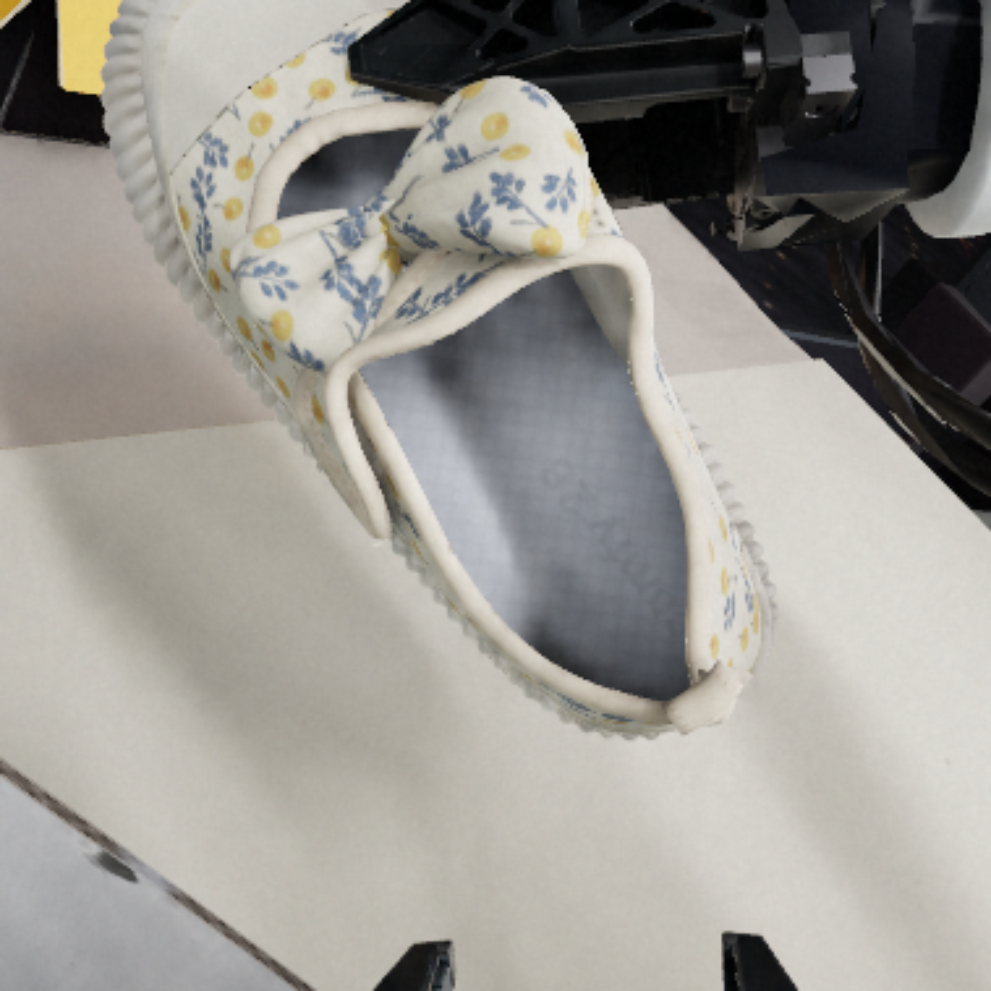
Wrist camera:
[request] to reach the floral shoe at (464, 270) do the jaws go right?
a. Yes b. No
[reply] b
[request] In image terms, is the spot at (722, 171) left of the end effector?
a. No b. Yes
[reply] a
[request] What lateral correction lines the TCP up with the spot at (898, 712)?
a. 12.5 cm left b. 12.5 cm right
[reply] b
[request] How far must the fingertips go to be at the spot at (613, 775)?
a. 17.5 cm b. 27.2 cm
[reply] b
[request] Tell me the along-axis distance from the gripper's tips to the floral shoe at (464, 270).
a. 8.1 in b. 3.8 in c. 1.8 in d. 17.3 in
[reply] b
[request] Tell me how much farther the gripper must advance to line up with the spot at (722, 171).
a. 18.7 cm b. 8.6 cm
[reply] a
